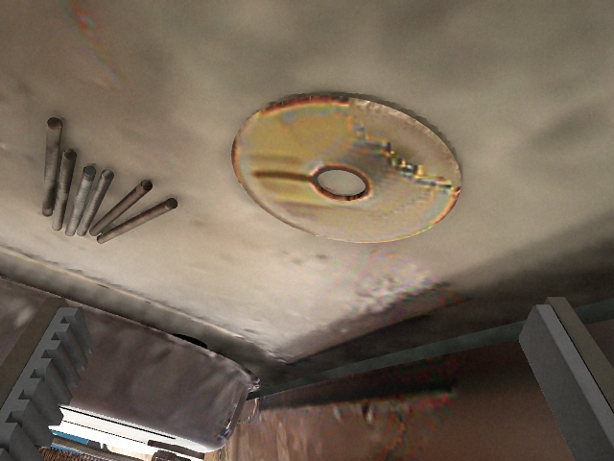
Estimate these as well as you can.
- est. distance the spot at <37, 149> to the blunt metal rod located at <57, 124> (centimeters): 2.8
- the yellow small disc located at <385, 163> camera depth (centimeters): 12.7
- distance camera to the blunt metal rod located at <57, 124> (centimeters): 14.3
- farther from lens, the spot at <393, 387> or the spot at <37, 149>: spot at <393, 387>
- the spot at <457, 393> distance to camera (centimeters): 16.3
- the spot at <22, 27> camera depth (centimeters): 11.5
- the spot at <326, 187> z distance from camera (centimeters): 14.7
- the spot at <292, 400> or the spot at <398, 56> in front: spot at <398, 56>
